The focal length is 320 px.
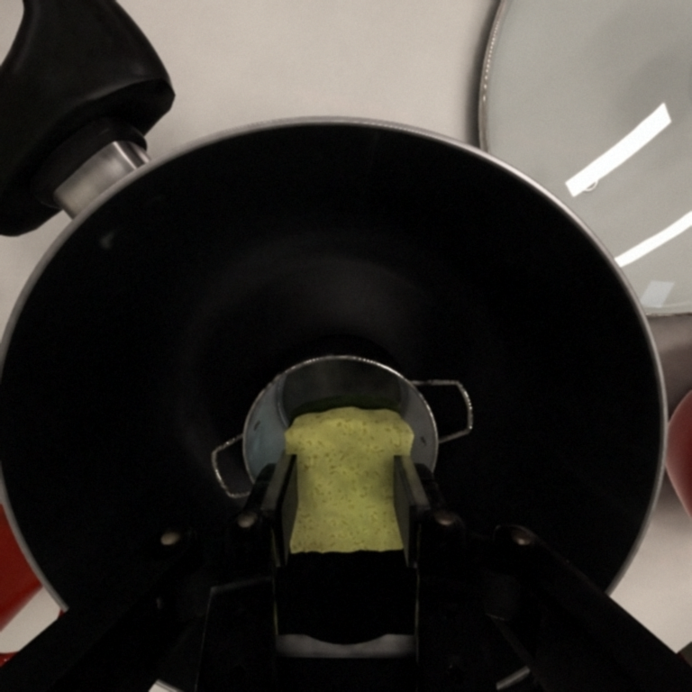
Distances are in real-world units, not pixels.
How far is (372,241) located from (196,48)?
0.144m

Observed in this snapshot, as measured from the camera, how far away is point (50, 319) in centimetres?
11.5

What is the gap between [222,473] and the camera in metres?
0.225

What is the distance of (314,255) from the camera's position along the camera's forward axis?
0.198 meters

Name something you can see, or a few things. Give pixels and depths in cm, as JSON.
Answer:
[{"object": "yellow sponge", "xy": [328, 470], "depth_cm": 12.5}]

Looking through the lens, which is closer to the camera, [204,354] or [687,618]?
[204,354]

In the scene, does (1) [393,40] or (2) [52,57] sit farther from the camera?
(1) [393,40]

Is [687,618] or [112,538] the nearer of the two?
[112,538]

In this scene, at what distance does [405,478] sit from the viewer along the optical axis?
10.9cm

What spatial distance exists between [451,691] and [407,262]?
0.183m

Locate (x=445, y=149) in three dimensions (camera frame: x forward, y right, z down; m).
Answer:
(0.095, 0.030, -0.059)

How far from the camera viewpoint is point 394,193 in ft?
0.489

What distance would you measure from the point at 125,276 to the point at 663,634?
1.550ft

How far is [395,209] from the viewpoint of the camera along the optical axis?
6.63 inches

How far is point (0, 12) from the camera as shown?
6.82 inches

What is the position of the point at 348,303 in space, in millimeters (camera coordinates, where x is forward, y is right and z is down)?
(205, 1, -28)

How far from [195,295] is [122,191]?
0.332 feet

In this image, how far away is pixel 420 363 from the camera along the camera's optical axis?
21.4cm
